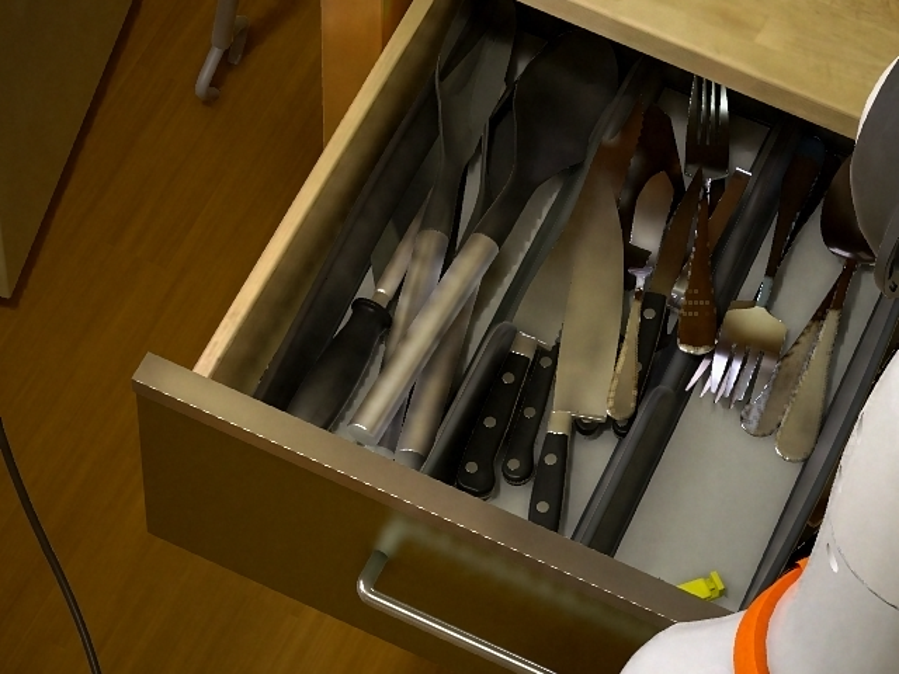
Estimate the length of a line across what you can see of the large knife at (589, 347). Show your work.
Real size ≈ 3.6 cm
Opposite edges: (560, 342), (616, 352)
Size in pixels = √((616 − 560)² + (352 − 342)²) = 57 px
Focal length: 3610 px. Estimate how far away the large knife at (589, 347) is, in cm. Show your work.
Distance from the camera = focal length × real size / size in pixels = 3610 × 3.6 / 57 = 228.0 cm
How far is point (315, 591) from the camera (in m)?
2.19
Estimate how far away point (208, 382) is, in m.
2.07
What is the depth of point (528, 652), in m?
2.13
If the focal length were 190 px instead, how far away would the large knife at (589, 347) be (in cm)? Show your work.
Distance from the camera = focal length × real size / size in pixels = 190 × 3.6 / 57 = 12.0 cm
